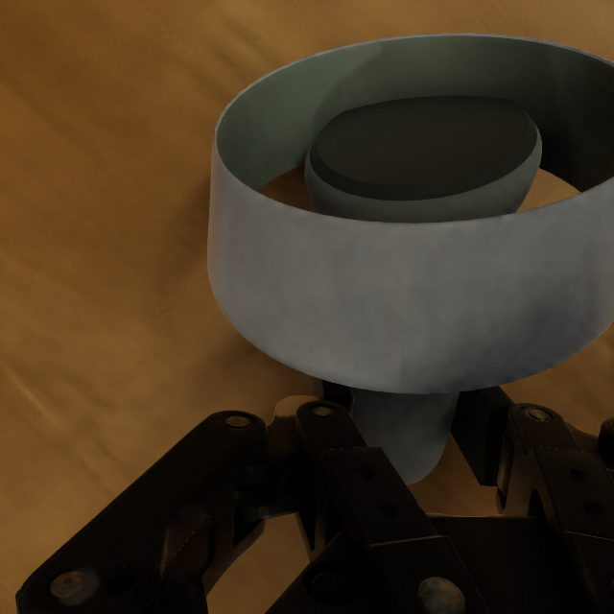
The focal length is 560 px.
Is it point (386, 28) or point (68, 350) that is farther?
point (68, 350)

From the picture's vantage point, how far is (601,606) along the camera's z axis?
0.069 meters

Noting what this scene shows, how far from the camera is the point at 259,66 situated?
0.616 feet

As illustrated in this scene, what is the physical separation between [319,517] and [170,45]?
16.2 cm

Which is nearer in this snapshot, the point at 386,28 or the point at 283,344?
the point at 283,344

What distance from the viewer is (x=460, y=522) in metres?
0.093

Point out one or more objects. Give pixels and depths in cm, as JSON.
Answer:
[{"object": "controller", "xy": [492, 280], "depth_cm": 8.0}]

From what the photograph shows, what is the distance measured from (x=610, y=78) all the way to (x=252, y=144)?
2.95 inches

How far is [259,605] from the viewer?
0.692ft

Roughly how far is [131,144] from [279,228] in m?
0.127

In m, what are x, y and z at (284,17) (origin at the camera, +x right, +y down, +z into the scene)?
(-0.007, -0.096, 0.185)

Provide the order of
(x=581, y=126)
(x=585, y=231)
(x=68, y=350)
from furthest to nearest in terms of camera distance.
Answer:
(x=68, y=350) > (x=581, y=126) > (x=585, y=231)

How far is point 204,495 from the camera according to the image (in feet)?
0.318

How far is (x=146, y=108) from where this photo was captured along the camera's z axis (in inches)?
7.57

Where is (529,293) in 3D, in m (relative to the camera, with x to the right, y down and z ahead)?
(0.032, -0.002, 0.081)

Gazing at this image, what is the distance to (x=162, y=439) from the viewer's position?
0.206 meters

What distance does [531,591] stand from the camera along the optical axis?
0.080 meters

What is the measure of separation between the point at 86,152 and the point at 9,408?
0.100 m
